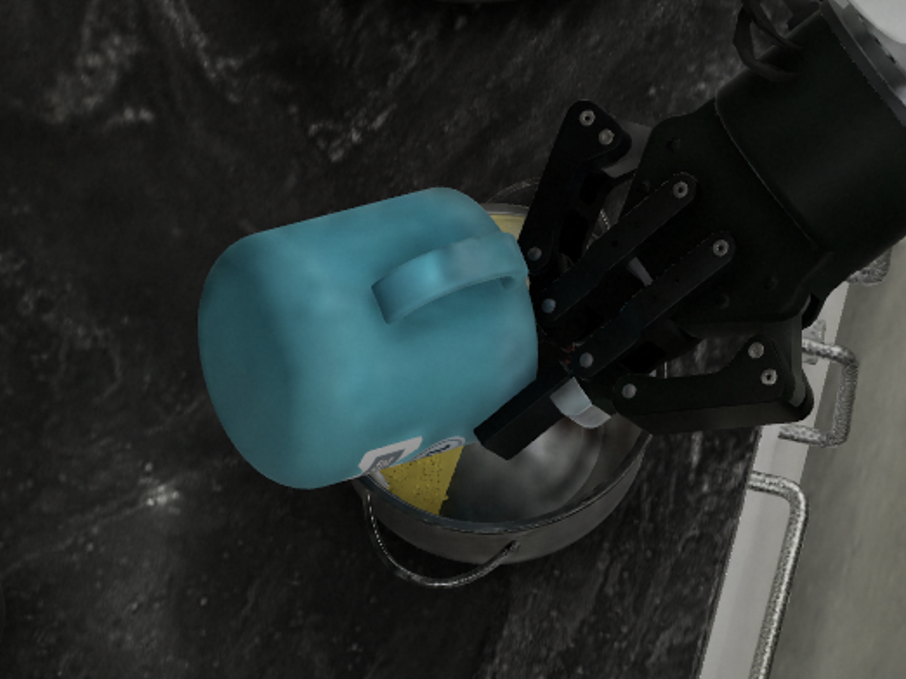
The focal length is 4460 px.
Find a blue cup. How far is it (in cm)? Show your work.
Location: (433, 351)
Edges: (204, 381), (531, 297)
Span in the image = √((531 - 204)² + (381 - 297)²) = 338 px
True span ≈ 11.1 cm
Distance = focal length · true span / span in the image = 4460 · 11.1 / 338 = 146.5 cm
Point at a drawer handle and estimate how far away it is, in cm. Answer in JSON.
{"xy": [794, 539], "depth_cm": 169.1}
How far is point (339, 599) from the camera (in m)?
1.55
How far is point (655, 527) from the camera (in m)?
1.56
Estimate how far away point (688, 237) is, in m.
1.43
